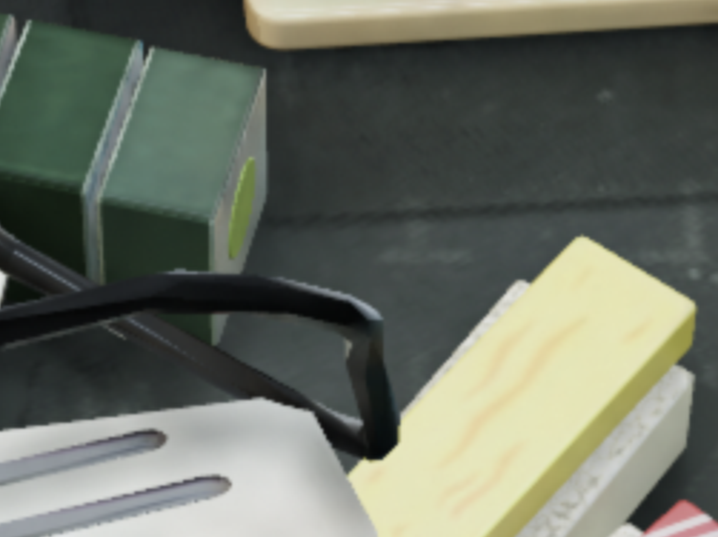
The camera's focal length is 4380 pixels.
Query: What is the distance between the camera and the yellow block @ <470, 429>? Tell me briefly.
Result: 28.4in.
Query: Estimate the distance that separates the spot at pixel <264, 487> and the green block @ <161, 215>. Tell me briefly.
Result: Around 9.1in.
Query: the depth at the green block @ <161, 215>? Tell me briefly.
Result: 29.4in from the camera.
Query: Of the two, the spot at pixel <264, 487> and the spot at pixel <573, 535>, which one is farther back? Tell me briefly.
Result: The spot at pixel <573, 535> is more distant.
Query: I need the actual distance from the yellow block @ <470, 429> to the spot at pixel <484, 67>, not the on-screen one. Tell me briefly.
Result: They're about 4.5in apart.
